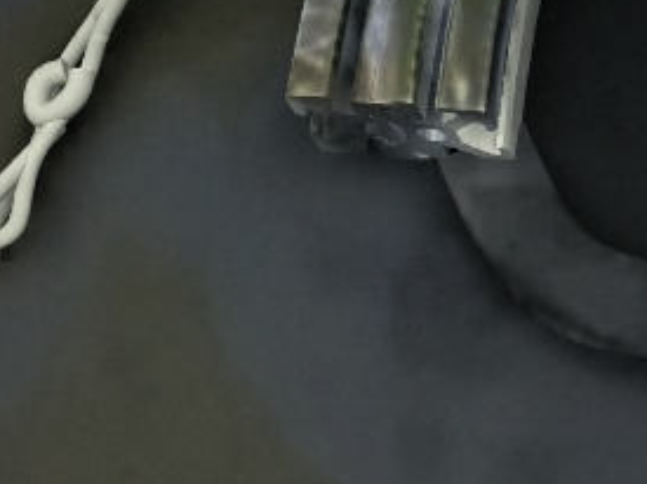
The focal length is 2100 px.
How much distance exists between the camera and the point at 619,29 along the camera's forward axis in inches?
13.09

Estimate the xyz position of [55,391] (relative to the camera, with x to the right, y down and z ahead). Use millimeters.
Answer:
(-43, 24, 337)

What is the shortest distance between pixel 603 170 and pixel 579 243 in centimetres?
1.6

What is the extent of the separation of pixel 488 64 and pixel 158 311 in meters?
0.07

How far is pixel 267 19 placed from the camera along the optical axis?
1.137ft

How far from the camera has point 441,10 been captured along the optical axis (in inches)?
12.57

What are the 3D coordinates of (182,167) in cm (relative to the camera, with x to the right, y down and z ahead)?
(-2.3, -1.2, 34.3)

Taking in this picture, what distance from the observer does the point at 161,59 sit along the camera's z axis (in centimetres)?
34.9

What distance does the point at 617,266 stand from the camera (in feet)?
1.03

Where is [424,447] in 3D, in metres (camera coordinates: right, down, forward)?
(0.015, 0.031, 0.322)

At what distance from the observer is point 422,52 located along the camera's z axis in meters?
0.31

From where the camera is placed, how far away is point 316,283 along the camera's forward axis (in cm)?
33.2

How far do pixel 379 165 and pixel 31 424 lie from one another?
6.9 cm

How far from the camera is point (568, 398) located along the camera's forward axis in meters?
0.32

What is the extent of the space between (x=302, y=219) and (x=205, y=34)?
3.7cm

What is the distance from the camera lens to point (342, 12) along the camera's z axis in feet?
1.03
